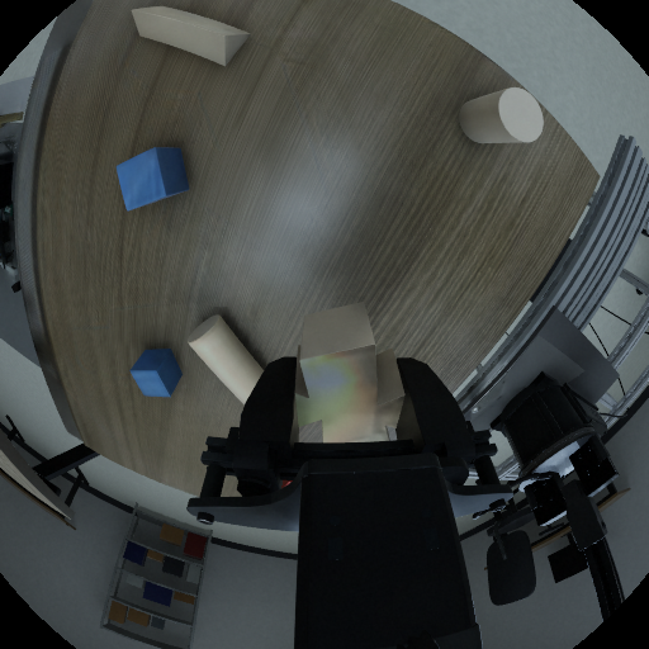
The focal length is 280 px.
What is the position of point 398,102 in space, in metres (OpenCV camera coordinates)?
(0.043, -0.128, 0.123)

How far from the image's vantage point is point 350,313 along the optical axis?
106 millimetres

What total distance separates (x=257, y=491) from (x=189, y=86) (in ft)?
0.682

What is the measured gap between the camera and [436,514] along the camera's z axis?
0.039 m

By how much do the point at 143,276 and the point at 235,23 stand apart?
0.620 ft

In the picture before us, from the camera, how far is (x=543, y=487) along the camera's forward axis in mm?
182

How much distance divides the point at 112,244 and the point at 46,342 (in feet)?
0.672

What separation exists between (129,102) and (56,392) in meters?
0.397

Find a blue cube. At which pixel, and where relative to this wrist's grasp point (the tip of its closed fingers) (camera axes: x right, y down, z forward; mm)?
(154,375), offset (-146, 18, 73)

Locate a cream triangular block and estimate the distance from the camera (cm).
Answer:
[217,41], 8.7 cm

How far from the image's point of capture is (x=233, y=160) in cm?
14.2

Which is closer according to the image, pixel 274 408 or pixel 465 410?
pixel 274 408

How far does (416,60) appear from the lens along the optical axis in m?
0.106

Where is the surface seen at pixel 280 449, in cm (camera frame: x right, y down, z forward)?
(-1.3, 3.8, 7.9)

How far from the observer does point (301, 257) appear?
17.6 cm

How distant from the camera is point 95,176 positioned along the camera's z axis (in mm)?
137

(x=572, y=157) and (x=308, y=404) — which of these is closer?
(x=308, y=404)

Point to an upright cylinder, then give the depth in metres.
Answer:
(484, 118), 0.100 metres

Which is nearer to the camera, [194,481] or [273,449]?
[273,449]

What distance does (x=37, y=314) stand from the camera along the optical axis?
202mm
